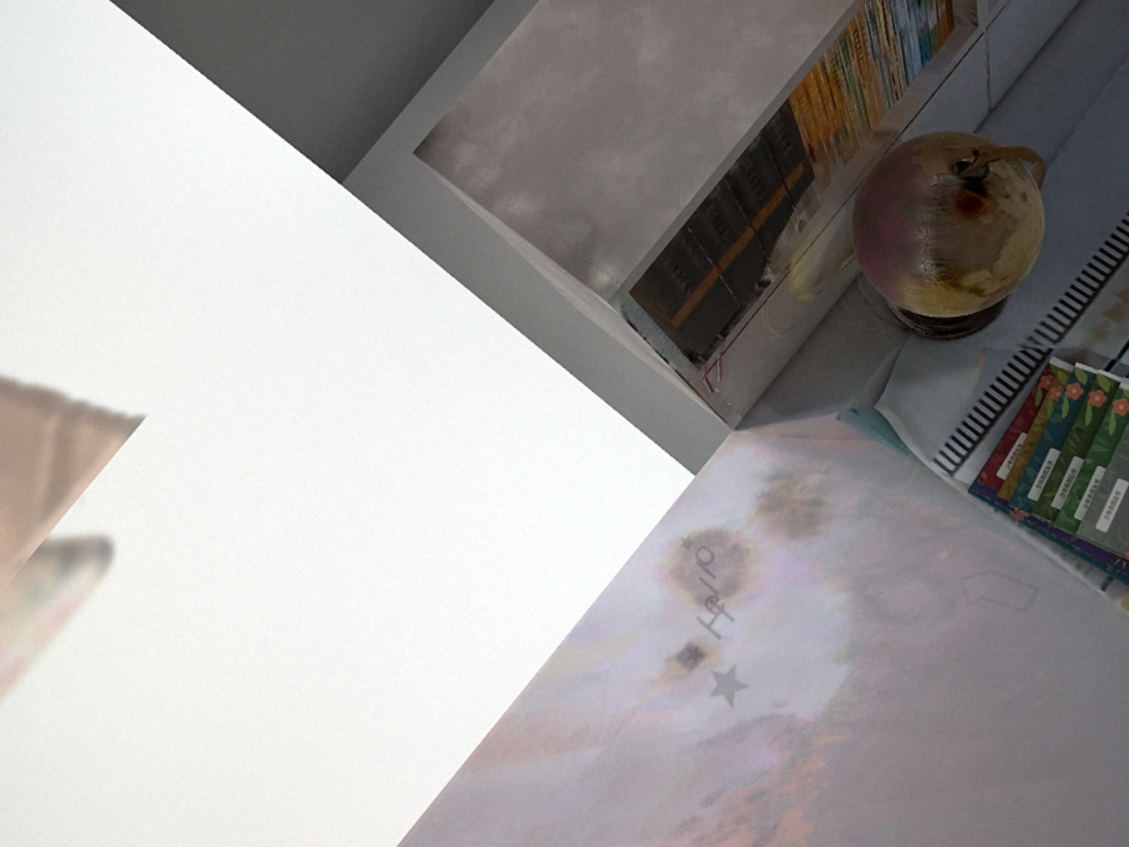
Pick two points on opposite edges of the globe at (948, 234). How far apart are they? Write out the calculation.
Physical size ≈ 18.9 cm
Edge pixels: (852, 209), (1037, 257)
Size in the image = √((1037 − 852)² + (257 − 209)²) = 191 px
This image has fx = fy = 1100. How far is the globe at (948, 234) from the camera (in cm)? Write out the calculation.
Distance = focal length × physical size / size in the image = 1100 × 18.9 / 191 = 108.8 cm
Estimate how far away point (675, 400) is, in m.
2.16
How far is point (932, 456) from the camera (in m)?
1.25
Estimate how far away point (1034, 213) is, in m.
1.08
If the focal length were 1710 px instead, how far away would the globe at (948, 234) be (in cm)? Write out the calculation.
Distance = focal length × physical size / size in the image = 1710 × 18.9 / 191 = 169.2 cm
